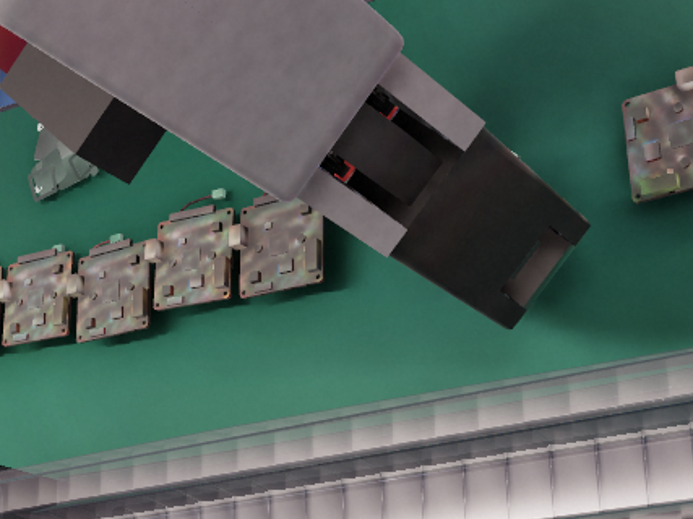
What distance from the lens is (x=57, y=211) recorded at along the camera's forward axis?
68.1 centimetres

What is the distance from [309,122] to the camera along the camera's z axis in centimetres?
33.1

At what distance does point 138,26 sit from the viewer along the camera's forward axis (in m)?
0.29

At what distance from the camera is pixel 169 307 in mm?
609

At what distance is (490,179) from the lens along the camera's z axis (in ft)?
1.33

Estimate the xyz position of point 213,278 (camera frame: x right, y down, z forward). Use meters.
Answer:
(-0.053, 0.007, 0.601)

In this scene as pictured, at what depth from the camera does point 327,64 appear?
32.5 cm

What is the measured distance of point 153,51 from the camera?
29.2cm

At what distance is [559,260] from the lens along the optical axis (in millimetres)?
471

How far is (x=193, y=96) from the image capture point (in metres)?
0.30
